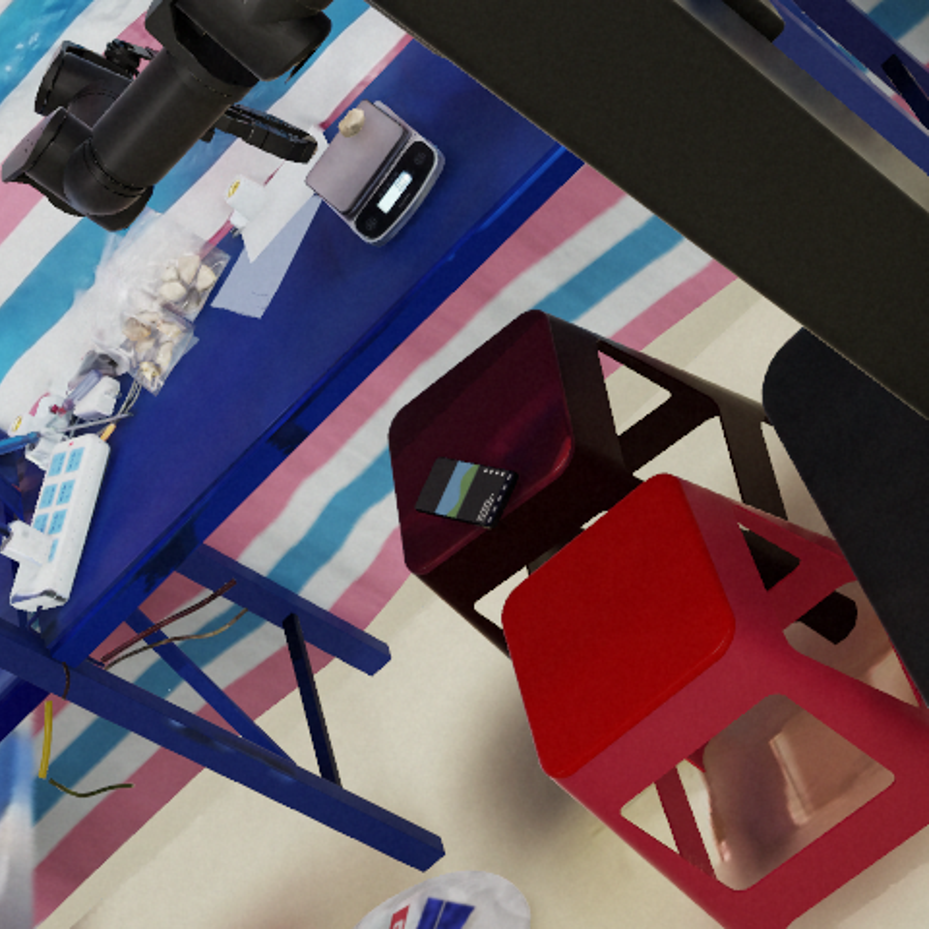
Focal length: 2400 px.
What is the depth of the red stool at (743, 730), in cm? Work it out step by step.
Physical span ≈ 48.9 cm
Opposite edges: (592, 523), (852, 878)
Apparent span = sqrt((852 - 592)^2 + (878 - 523)^2) = 440 px
Depth = focal length * physical span / apparent span = 2400 * 48.9 / 440 = 266.7 cm
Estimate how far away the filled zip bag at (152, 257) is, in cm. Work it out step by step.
Physical span ≈ 13.7 cm
Opposite edges: (121, 240), (210, 291)
Apparent span = sqrt((210 - 121)^2 + (291 - 240)^2) = 103 px
Depth = focal length * physical span / apparent span = 2400 * 13.7 / 103 = 319.2 cm
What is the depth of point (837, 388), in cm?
268.8
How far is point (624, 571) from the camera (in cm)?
261.3
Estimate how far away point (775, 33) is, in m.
2.15
